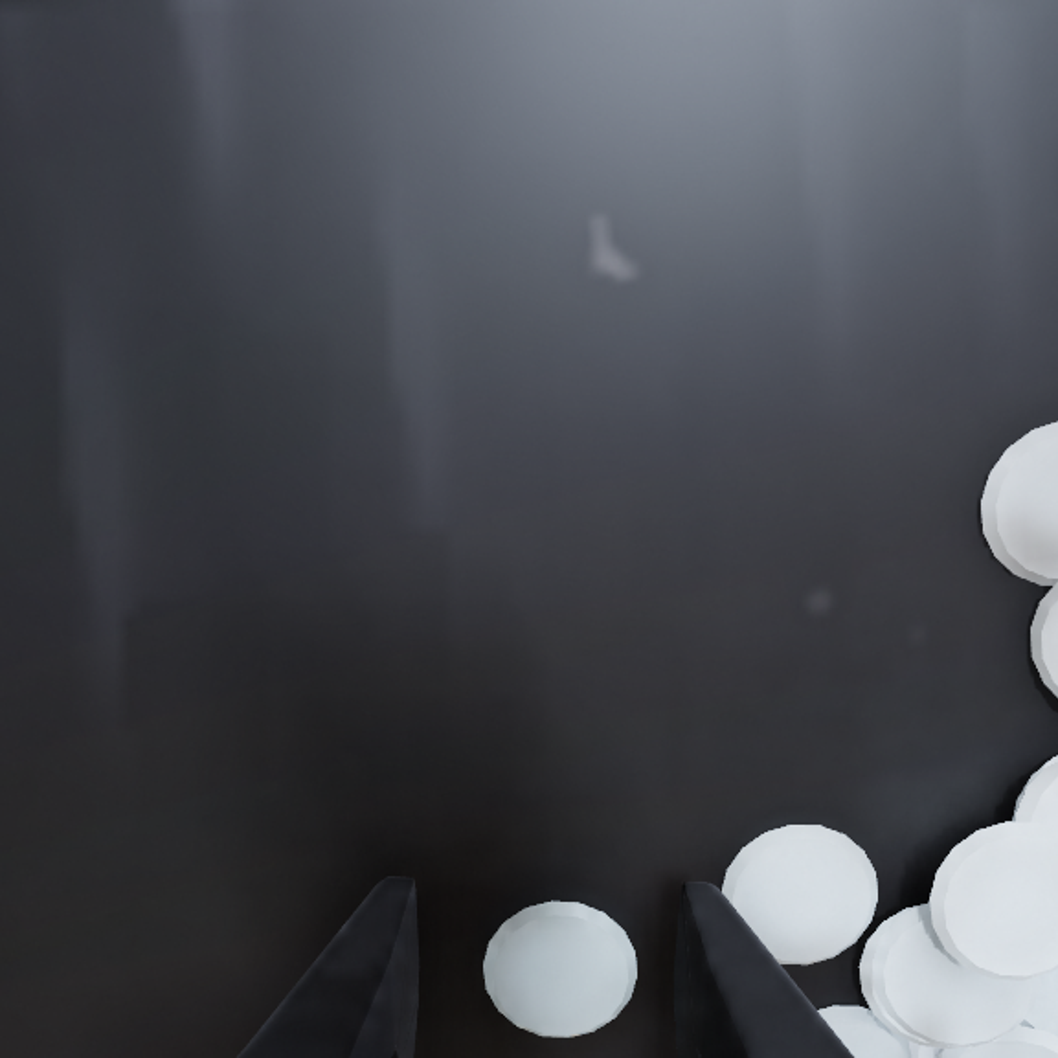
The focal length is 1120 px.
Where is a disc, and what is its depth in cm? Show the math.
Location: (1035, 897)
Edge pixels: (1014, 822), (1014, 980)
Span in the image = 980 - 822 = 158 px
Physical span ≈ 1.5 cm
Depth = focal length * physical span / span in the image = 1120 * 1.5 / 158 = 10.6 cm
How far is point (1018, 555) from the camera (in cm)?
10.4
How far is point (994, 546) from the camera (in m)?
0.105
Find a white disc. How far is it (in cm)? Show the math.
Location: (537, 956)
Edge pixels: (483, 969), (637, 969)
Span in the image = 637 - 483 = 154 px
Physical span ≈ 1.6 cm
Depth = focal length * physical span / span in the image = 1120 * 1.6 / 154 = 11.6 cm
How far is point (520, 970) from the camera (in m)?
0.114
